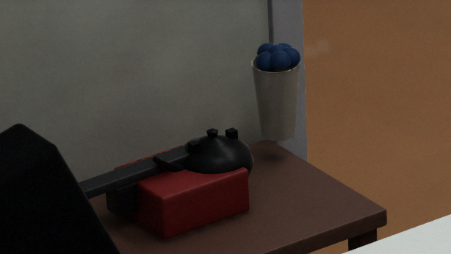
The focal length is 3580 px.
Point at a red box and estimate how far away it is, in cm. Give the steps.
Position in the image: (157, 204)
Edges: (130, 217), (248, 176)
Size in the image = sqrt((248 - 130)^2 + (217 - 176)^2) = 125 px
Real size: about 16.7 cm
Distance = focal length * real size / size in the image = 3580 * 16.7 / 125 = 478.3 cm
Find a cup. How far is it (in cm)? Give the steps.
Position in the image: (270, 88)
Edges: (256, 98), (297, 100)
Size in the image = sqrt((297 - 256)^2 + (100 - 98)^2) = 41 px
Real size: about 5.7 cm
Distance = focal length * real size / size in the image = 3580 * 5.7 / 41 = 497.7 cm
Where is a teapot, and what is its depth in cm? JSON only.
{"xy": [219, 150], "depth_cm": 481.3}
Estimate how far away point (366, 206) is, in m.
4.85
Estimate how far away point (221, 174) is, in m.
4.80
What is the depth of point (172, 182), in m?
4.78
